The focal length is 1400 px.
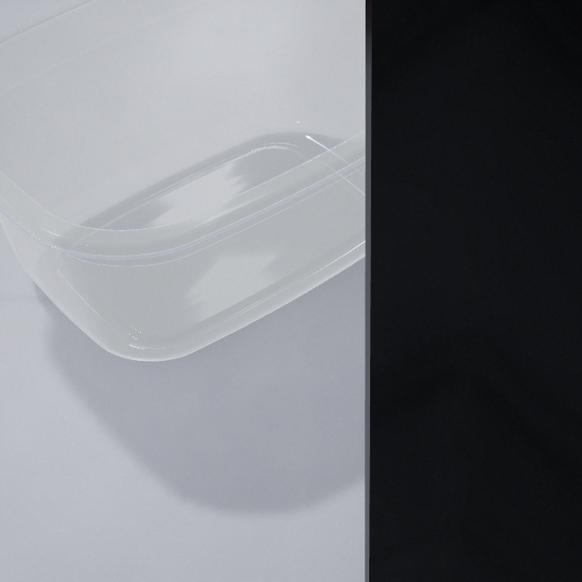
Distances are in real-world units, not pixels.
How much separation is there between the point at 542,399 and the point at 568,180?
0.126 feet

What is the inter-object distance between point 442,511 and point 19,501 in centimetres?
20.0

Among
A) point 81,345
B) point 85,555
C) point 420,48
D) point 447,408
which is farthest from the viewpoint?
point 81,345

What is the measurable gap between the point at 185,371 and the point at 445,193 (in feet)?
0.839

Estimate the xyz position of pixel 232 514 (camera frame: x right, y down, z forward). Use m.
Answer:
(-0.016, 0.061, 0.382)

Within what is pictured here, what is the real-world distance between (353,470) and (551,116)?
0.795 ft

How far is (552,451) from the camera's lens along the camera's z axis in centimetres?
19.8

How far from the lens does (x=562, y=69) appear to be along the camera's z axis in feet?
0.509

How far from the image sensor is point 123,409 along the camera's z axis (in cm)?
41.0

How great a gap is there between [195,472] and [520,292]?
22.6 centimetres

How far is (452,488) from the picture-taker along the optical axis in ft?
0.689

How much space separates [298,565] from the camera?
1.211 ft

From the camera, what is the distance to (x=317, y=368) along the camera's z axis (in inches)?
16.51

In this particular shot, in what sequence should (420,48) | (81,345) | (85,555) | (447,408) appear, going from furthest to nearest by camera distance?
(81,345) > (85,555) > (447,408) > (420,48)

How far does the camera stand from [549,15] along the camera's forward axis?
0.496 ft

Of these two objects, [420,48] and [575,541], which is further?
[575,541]

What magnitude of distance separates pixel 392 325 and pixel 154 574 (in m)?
0.198

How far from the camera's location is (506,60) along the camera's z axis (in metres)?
0.156

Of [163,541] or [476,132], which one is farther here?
[163,541]

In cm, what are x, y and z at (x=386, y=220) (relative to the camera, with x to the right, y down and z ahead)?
(1.2, -0.9, 17.8)

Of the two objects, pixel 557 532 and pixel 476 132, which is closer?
pixel 476 132

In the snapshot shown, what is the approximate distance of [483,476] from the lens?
206mm

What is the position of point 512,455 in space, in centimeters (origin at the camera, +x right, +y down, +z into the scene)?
(3.2, 2.3, 20.1)
